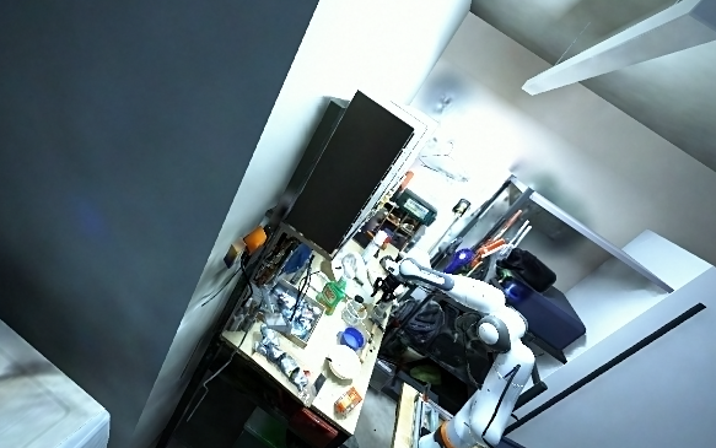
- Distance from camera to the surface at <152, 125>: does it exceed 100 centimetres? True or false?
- false
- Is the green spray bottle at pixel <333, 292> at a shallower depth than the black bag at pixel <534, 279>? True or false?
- true
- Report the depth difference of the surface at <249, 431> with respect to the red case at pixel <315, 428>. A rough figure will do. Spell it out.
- twenty-four centimetres
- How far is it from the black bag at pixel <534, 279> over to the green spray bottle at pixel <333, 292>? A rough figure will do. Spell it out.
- one hundred twenty-five centimetres
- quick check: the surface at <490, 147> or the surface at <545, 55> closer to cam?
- the surface at <545, 55>
